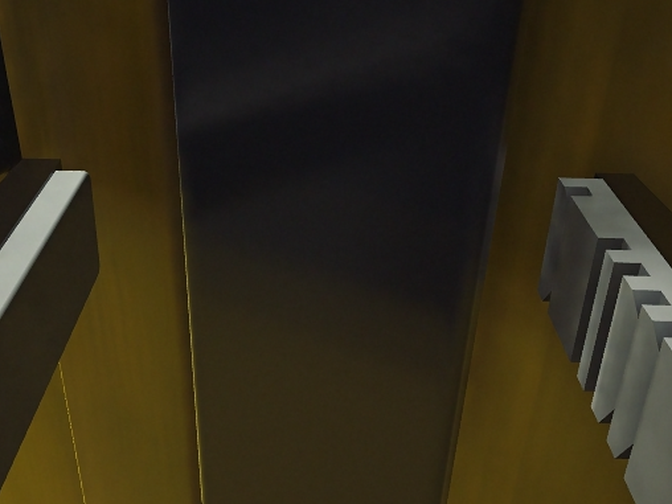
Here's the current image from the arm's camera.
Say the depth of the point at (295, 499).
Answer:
around 92 millimetres
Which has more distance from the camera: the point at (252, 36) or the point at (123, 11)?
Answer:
the point at (123, 11)
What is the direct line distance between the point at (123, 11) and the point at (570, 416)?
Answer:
around 83 millimetres
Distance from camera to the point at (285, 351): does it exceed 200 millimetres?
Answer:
no
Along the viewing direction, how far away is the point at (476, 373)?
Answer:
around 121 millimetres
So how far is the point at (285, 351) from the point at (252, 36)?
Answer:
around 31 millimetres
